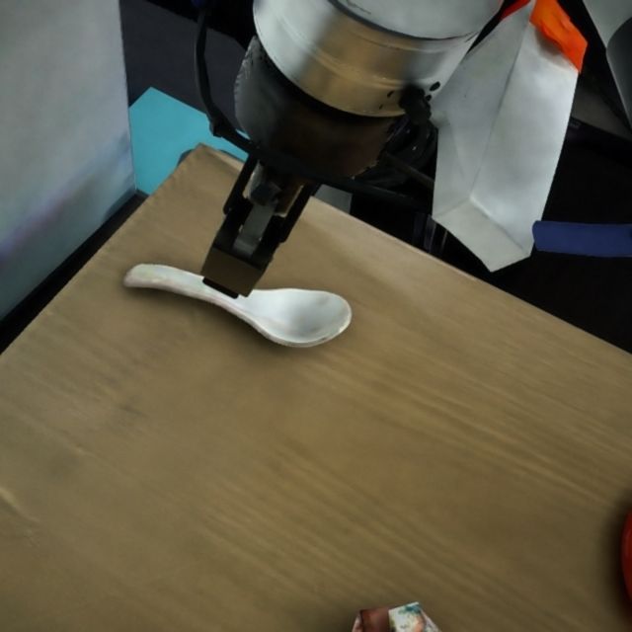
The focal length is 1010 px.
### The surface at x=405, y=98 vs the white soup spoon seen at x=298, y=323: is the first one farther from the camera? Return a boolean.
False

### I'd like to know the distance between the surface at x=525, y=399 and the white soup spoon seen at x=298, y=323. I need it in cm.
Approx. 14.0 cm.

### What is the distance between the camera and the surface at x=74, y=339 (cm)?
Approx. 59.1 cm.

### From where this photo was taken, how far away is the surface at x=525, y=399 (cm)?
Approx. 58.7 cm.

